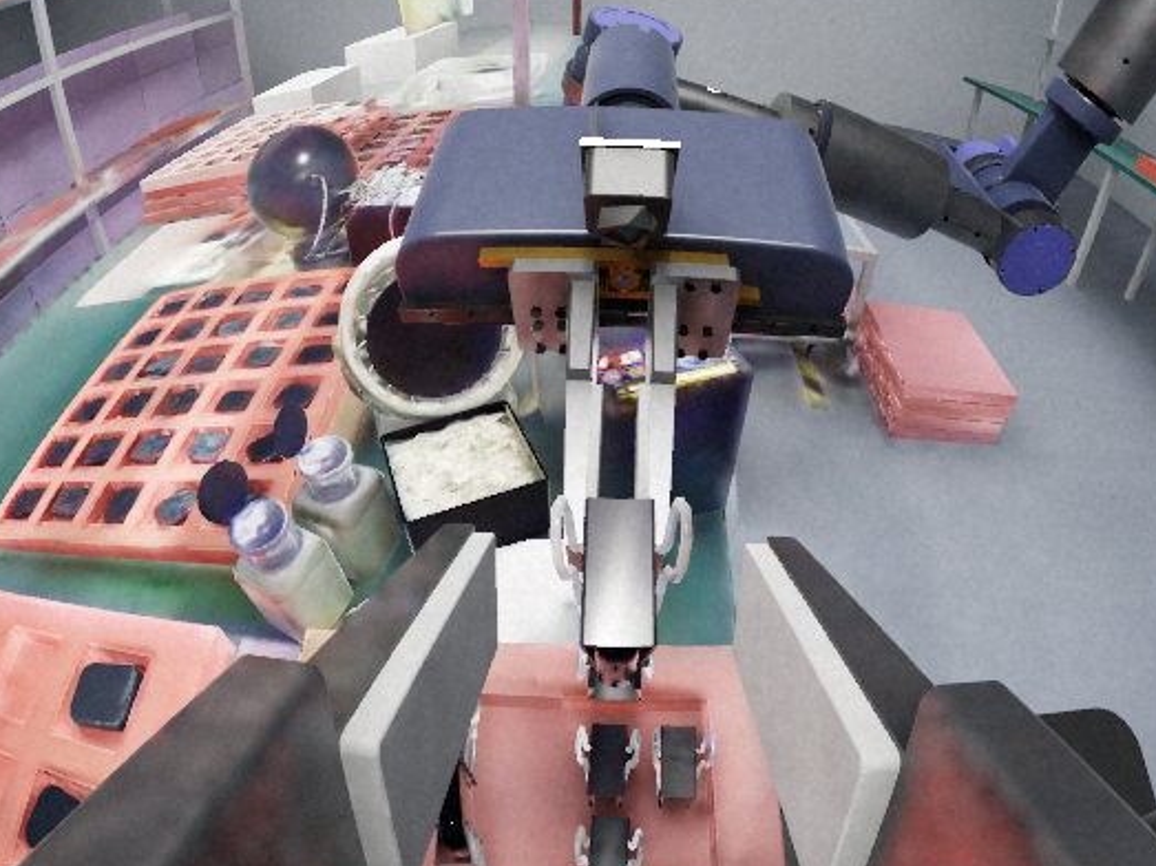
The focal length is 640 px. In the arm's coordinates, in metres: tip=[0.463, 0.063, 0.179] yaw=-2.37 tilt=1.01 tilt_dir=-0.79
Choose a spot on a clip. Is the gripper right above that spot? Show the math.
Clip: pixel (613, 602)
Going straight down, the gripper lands at: (604, 854)
Error right in the image ≈ 0.000 m
Error up in the image ≈ 0.020 m
Image right, in the arm's axes = (cos(yaw), sin(yaw)) = (cos(-2.37), sin(-2.37)) = (-0.717, -0.697)
Image up, in the arm's axes = (-sin(yaw), cos(yaw)) = (0.697, -0.717)
Move = error right × image right + error up × image up = 0.000 × (-0.717, -0.697) + 0.020 × (0.697, -0.717) = (0.014, -0.014) m
New position = tip + move = (0.463, 0.063) + (0.014, -0.014) = (0.477, 0.049) m
Length of the move = √(0.014² + (-0.014)²) = 0.01980 m
Lined up (within 0.02 m)? 0.01980 < 0.02, so yes
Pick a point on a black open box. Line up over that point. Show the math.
Black open box: pixel (511, 526)
Going straight down, the gripper lands at: (604, 854)
Error right in the image ≈ -0.072 m
Error up in the image ≈ 0.232 m
Image right, in the arm's axes = (cos(yaw), sin(yaw)) = (cos(-2.37), sin(-2.37)) = (-0.717, -0.697)
Image up, in the arm's axes = (-sin(yaw), cos(yaw)) = (0.697, -0.717)
Move = error right × image right + error up × image up = -0.072 × (-0.717, -0.697) + 0.232 × (0.697, -0.717) = (0.213, -0.116) m
New position = tip + move = (0.463, 0.063) + (0.213, -0.116) = (0.676, -0.053) m
Length of the move = √(0.213² + (-0.116)²) = 0.243 m
Lined up before moving (within 0.02 m)? 0.243 ≥ 0.02, so no
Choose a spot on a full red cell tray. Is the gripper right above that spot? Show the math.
Full red cell tray: pixel (217, 548)
Going straight down, the gripper lands at: (604, 854)
Error right in the image ≈ -0.294 m
Error up in the image ≈ 0.195 m
Image right, in the arm's axes = (cos(yaw), sin(yaw)) = (cos(-2.37), sin(-2.37)) = (-0.717, -0.697)
Image up, in the arm's axes = (-sin(yaw), cos(yaw)) = (0.697, -0.717)
Move = error right × image right + error up × image up = -0.294 × (-0.717, -0.697) + 0.195 × (0.697, -0.717) = (0.347, 0.065) m
New position = tip + move = (0.463, 0.063) + (0.347, 0.065) = (0.810, 0.128) m
Length of the move = √(0.347² + 0.065²) = 0.353 m
Lined up (within 0.02 m)? 0.353 ≥ 0.02, so no
